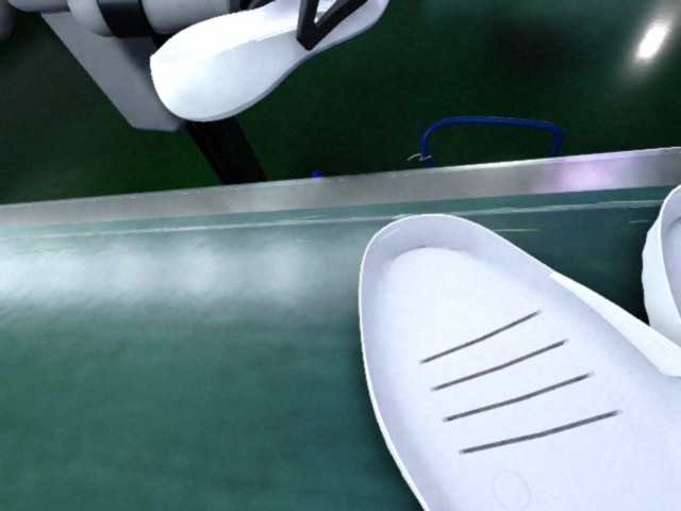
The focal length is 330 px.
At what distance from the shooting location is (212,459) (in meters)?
0.139

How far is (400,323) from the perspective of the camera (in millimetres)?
140

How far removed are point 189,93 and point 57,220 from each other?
14.8cm

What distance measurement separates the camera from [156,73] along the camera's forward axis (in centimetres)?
21.9

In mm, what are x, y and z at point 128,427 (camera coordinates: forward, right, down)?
(154, -98, 79)

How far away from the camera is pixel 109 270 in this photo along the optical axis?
21.3 cm

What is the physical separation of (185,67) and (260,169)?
3.300 ft

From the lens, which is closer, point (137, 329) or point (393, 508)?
point (393, 508)

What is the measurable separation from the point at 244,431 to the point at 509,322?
119 millimetres

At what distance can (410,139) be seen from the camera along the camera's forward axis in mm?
2043

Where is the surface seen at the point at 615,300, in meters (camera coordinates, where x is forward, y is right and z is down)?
(0.141, 0.116, 0.019)

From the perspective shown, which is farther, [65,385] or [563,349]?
[65,385]

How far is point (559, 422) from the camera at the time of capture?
114 mm

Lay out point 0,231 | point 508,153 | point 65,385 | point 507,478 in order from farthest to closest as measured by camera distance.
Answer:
point 508,153, point 0,231, point 65,385, point 507,478

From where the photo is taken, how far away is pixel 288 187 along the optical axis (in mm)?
223

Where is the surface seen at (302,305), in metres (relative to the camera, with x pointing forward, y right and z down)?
(0.171, -0.019, 0.025)

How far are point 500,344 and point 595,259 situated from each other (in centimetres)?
6.7

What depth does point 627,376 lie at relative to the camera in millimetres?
117

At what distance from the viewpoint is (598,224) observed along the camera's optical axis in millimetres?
162

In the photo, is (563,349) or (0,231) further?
(0,231)

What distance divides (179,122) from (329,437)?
87.5cm

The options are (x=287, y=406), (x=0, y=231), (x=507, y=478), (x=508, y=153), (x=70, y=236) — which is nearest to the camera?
(x=507, y=478)

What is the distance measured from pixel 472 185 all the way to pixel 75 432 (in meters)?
0.239
